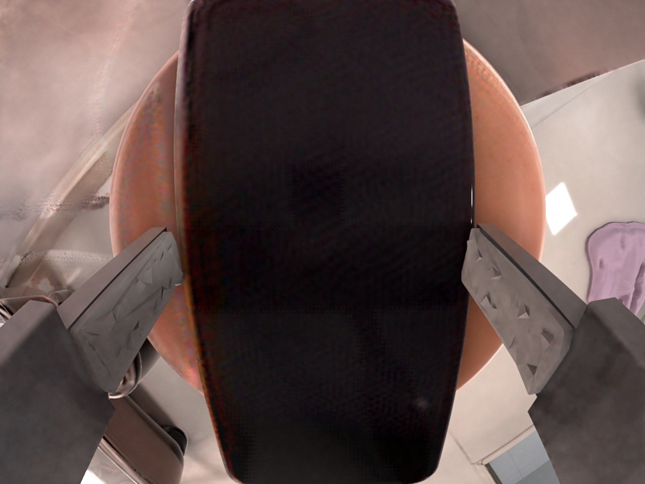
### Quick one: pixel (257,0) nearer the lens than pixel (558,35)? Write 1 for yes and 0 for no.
1

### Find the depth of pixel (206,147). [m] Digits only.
0.070

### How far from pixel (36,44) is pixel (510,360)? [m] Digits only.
0.515

